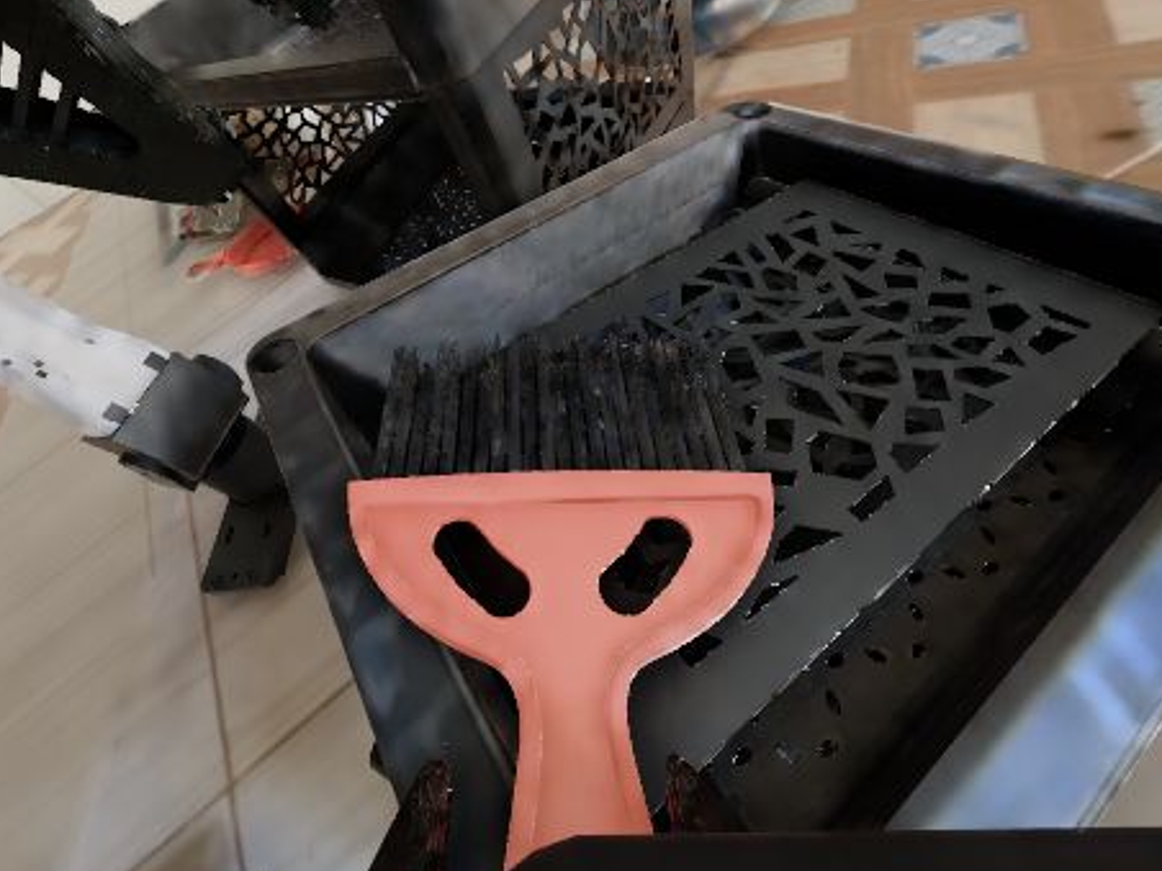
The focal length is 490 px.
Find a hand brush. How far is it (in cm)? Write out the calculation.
Location: (587, 512)
Edge pixels: (429, 634), (771, 479)
Span in the image = sqrt((771 - 429)**2 + (634 - 479)**2) = 375 px
Actual span ~ 11.4 cm
Distance from the camera = focal length * actual span / span in the image = 490 * 11.4 / 375 = 14.9 cm
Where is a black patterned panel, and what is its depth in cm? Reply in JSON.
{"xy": [661, 697], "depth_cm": 13.5}
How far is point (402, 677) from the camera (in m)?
0.130
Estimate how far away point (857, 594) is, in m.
0.144
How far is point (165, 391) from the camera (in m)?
0.322
